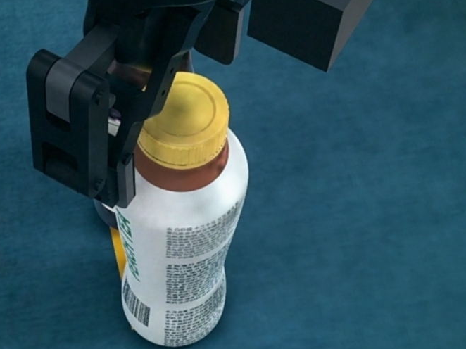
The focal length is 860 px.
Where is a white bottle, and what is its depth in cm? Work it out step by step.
Location: (162, 240)
Opposite edges: (117, 221), (230, 243)
Apparent span = sqrt((230 - 117)**2 + (243 - 221)**2) = 115 px
Real span ~ 5.9 cm
Distance from the camera = focal length * real span / apparent span = 860 * 5.9 / 115 = 44.1 cm
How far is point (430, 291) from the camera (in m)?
0.573
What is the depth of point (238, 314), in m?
0.557
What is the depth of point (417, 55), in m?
0.680
